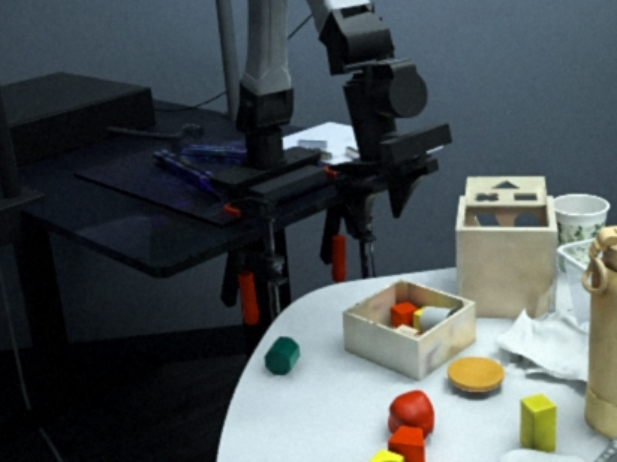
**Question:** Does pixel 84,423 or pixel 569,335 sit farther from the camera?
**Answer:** pixel 84,423

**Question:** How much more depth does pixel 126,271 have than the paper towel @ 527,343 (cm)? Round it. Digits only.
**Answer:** 131

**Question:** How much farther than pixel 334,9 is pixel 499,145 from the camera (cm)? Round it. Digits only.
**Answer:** 137

